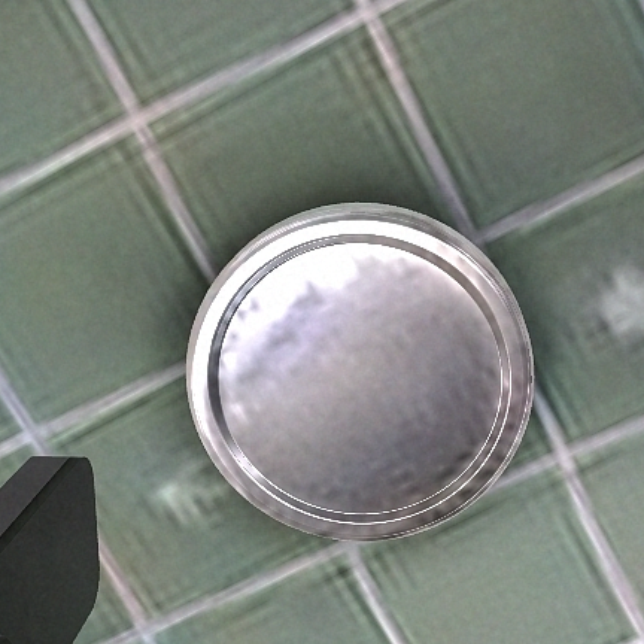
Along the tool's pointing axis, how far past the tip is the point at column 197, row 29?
2.8 in

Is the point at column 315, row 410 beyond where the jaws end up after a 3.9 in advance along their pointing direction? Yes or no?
no

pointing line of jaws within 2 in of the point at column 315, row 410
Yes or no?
yes

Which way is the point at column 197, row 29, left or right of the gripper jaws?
left

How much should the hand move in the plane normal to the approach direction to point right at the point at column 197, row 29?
left: 1.6 in, up: 2.6 in

